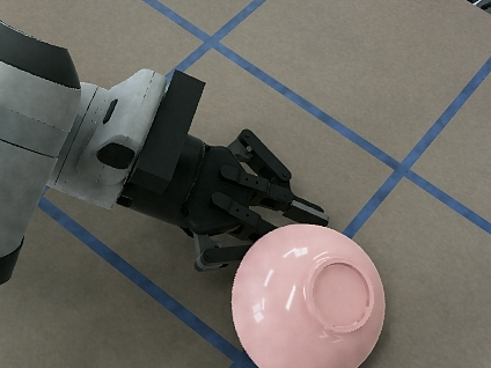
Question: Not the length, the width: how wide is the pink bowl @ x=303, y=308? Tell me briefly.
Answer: Around 12.5cm across.

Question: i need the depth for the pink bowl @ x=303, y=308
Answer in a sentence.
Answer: It's 55.7cm away.

